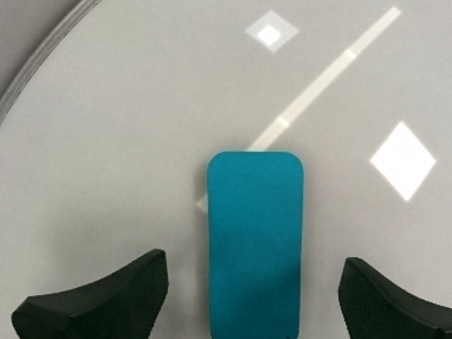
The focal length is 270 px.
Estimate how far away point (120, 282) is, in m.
0.08
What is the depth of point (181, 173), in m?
0.15
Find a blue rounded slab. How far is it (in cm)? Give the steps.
Pixel: (252, 289)
Endpoints: (209, 250), (301, 250)
Apparent span = 301 - 209 = 92 px
Real span ≈ 4.7 cm
Depth = focal length × real span / apparent span = 270 × 4.7 / 92 = 13.8 cm
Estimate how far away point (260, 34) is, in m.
0.15
